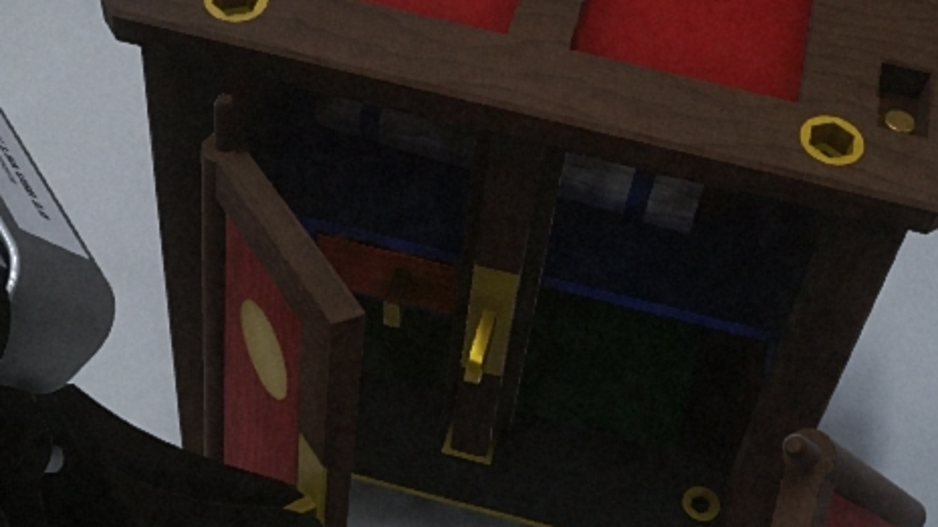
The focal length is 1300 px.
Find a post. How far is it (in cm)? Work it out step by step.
Pixel: (495, 273)
Endpoints: (457, 287), (536, 303)
Span in pixels = √((536 - 457)² + (303 - 287)²) = 81 px
Real span ≈ 2.2 cm
Distance from the camera = focal length × real span / span in pixels = 1300 × 2.2 / 81 = 35.3 cm
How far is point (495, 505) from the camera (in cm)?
43.3
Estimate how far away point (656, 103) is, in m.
0.283
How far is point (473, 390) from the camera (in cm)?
38.5
